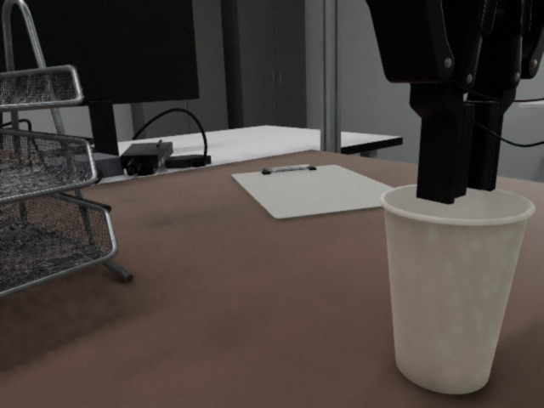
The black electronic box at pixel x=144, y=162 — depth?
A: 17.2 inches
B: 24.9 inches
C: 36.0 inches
C
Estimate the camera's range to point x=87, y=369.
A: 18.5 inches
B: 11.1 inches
B
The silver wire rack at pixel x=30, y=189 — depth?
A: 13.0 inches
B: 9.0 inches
A
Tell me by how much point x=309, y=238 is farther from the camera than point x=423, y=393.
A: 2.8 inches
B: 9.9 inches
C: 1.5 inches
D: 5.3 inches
B
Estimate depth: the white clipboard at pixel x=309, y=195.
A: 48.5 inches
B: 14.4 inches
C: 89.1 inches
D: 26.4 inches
D
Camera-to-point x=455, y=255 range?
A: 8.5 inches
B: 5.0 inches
A
